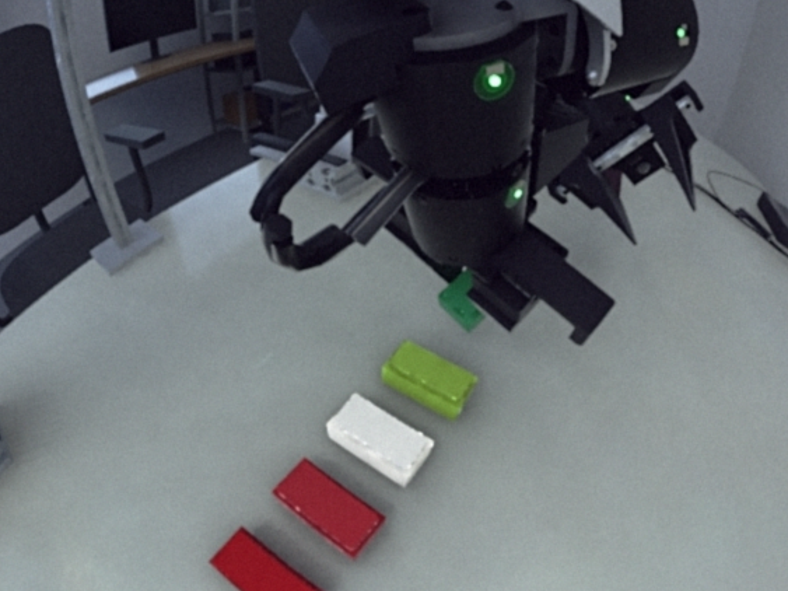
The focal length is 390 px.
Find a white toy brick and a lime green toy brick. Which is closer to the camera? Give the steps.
White toy brick: pixel (360, 430), depth ~ 24.0 cm
Lime green toy brick: pixel (420, 381), depth ~ 27.2 cm
Depths: 24.0 < 27.2
Answer: white toy brick
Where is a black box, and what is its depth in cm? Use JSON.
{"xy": [780, 223], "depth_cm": 57.3}
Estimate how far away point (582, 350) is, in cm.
33.1
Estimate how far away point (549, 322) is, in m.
0.353
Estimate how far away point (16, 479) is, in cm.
19.1
